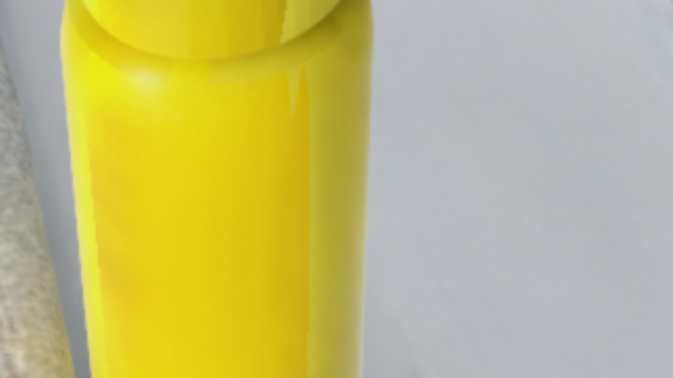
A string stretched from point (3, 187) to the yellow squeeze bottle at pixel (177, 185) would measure 10.2 cm.
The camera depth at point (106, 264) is 32.2 cm.
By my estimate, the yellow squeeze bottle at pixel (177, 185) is 30.1 cm from the camera.
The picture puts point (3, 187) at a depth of 39.5 cm.
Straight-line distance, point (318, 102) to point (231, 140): 1.4 cm.
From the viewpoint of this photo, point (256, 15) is 28.7 cm away.
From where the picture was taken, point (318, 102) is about 30.0 cm away.
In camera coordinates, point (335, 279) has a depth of 32.8 cm.
